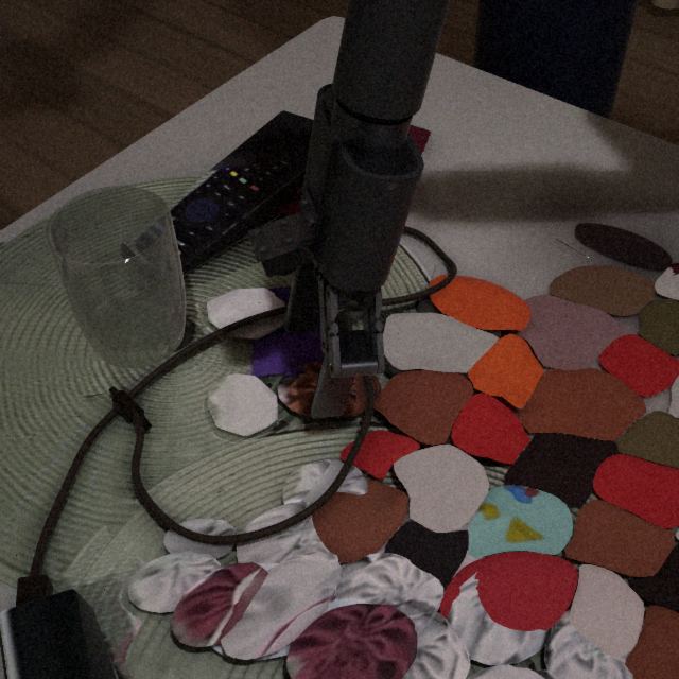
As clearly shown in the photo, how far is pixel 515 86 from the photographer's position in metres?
0.91

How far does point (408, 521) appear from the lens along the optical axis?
0.55 meters

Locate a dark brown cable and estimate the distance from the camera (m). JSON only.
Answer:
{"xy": [134, 408], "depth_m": 0.620}

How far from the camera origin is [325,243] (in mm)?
507

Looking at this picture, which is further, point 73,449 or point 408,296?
point 408,296

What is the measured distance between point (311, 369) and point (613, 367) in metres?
0.22

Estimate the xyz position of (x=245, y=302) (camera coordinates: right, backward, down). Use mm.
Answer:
(-72, -694, -28)

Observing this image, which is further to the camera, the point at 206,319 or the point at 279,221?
the point at 206,319

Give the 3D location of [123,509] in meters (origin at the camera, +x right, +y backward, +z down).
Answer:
(-0.139, -0.582, 0.110)

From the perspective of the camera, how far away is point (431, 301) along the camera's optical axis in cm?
68.8

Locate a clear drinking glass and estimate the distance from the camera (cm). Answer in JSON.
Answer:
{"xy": [118, 229], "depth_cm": 65.7}

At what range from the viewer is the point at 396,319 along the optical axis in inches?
26.41

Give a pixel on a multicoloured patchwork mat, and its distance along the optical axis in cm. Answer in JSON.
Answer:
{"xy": [442, 471], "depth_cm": 57.5}

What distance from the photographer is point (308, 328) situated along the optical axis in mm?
643

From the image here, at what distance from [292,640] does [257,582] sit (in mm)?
40

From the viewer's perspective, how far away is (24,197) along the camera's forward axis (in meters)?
1.99

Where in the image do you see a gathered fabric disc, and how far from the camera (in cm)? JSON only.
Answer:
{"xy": [489, 641], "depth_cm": 50.1}

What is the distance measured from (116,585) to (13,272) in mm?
310

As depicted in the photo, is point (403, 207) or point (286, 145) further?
point (286, 145)

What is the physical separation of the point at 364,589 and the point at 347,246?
19.9cm

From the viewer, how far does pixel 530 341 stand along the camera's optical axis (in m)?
0.66
